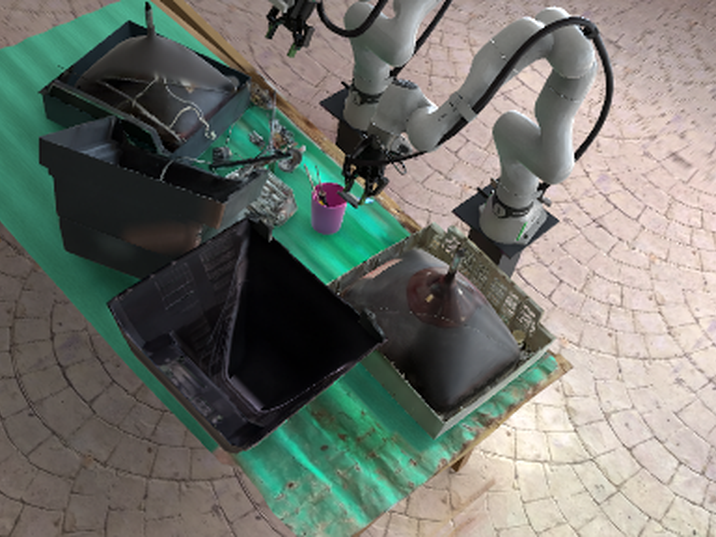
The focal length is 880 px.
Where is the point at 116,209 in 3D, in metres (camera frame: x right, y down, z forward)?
(-0.602, -0.146, 2.181)

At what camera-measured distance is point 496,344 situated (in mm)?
2289

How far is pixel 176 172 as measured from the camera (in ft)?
8.395

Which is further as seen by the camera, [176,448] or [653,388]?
[653,388]

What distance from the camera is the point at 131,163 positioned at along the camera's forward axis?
257.1 centimetres

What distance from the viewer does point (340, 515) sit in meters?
2.088

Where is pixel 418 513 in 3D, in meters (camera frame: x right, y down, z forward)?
(0.202, 0.819, 2.948)

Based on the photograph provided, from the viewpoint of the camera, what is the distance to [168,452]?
2954 millimetres

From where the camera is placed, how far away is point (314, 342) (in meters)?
2.211

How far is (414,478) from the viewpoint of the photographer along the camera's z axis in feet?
7.139

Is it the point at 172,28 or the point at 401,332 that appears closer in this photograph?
the point at 401,332

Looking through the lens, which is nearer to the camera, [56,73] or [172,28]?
[56,73]

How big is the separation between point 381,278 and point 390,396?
1.018ft

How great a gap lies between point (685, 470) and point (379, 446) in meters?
1.503

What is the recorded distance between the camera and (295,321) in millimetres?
2234

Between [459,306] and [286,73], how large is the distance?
2318 mm

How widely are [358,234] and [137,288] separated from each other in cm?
81.3
